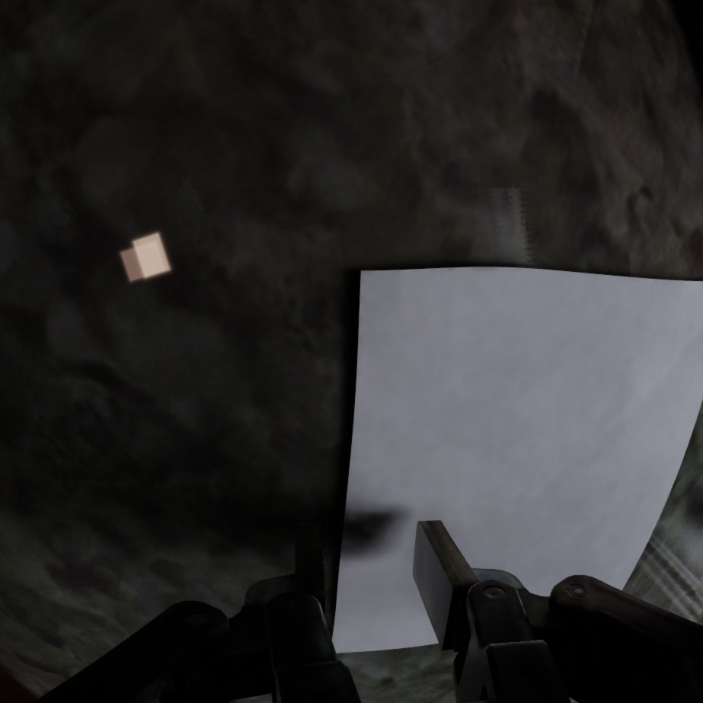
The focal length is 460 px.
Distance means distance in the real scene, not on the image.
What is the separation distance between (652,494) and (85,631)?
0.801 feet

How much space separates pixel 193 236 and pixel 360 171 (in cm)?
4.3

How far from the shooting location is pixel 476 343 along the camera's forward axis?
0.123 meters

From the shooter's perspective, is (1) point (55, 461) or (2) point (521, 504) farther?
(2) point (521, 504)

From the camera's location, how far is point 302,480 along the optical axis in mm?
133

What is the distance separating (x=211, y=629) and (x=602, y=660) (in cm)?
8.7

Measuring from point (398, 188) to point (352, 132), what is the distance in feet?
0.059

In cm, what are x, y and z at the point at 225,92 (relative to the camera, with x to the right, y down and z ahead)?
(-2.8, -6.0, 9.3)

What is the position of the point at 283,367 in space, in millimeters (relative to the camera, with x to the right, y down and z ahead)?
(-17, 4, 119)

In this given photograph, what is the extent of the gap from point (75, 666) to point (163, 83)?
0.238 metres

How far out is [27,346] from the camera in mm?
104

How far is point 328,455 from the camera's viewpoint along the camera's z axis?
13.1 cm

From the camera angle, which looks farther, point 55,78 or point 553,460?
point 553,460

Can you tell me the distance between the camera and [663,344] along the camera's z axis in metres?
0.139

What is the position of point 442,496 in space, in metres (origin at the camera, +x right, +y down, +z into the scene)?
(0.029, 0.046, 0.142)

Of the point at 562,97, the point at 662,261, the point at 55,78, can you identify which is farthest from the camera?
the point at 662,261

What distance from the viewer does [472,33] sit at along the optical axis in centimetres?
9.7

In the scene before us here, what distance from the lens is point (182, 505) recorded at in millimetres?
130

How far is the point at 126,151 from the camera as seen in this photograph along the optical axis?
9.3 centimetres

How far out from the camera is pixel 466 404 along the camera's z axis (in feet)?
0.428

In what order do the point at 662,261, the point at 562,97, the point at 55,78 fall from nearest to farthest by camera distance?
the point at 55,78, the point at 562,97, the point at 662,261

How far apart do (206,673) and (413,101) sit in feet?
0.453

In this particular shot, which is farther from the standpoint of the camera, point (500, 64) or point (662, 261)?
point (662, 261)
